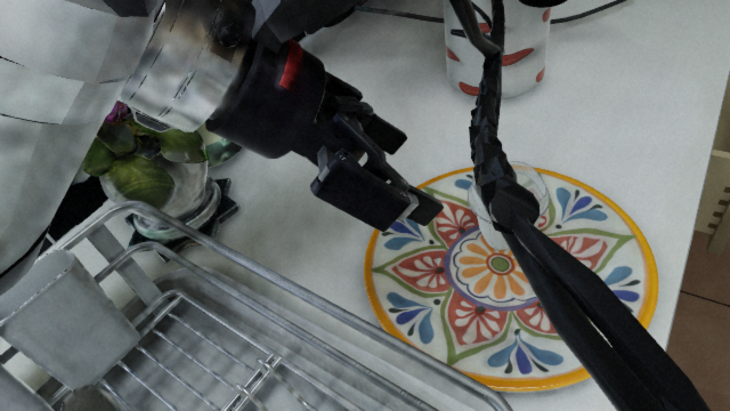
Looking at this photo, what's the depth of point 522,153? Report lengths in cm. 60.0
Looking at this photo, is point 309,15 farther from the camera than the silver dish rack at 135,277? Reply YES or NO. NO.
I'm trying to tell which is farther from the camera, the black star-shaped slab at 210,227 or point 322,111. black star-shaped slab at 210,227
